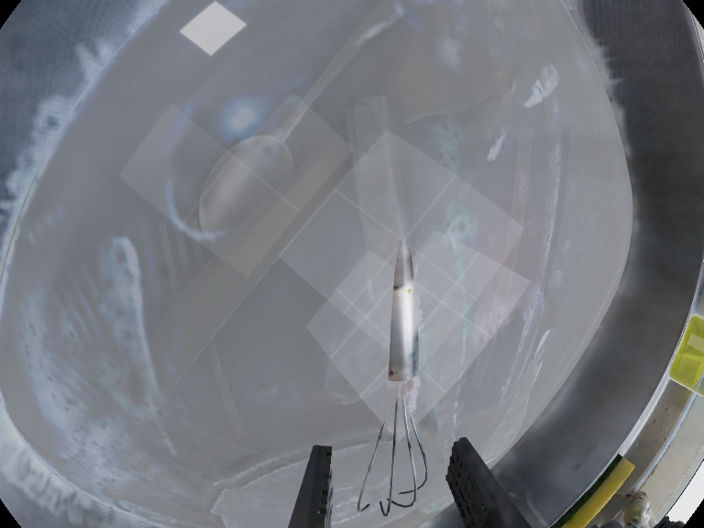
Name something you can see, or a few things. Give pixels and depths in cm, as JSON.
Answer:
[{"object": "metal whisk", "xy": [402, 369], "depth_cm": 10.5}]

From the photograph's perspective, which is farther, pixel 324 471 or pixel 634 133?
pixel 634 133

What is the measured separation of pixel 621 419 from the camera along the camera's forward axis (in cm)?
13.5

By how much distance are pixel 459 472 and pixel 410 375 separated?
44 mm

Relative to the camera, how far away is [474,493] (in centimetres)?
6.7

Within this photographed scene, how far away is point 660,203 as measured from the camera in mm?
142

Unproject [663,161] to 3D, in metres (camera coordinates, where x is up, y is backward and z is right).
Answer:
(0.077, -0.118, 0.234)

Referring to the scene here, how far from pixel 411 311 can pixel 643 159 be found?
23.0 centimetres

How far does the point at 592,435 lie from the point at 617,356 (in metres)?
0.07

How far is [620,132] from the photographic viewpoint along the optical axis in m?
0.14

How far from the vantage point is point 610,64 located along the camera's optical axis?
0.10m

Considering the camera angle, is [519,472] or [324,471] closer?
[324,471]

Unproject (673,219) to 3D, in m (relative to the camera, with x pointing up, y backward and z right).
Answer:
(0.038, -0.136, 0.272)

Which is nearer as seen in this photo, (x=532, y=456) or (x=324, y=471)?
(x=324, y=471)

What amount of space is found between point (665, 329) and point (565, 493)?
159mm

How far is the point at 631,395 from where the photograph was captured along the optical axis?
0.14m

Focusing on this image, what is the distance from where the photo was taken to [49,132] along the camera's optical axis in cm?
4.4

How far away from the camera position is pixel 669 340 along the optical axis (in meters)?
0.13
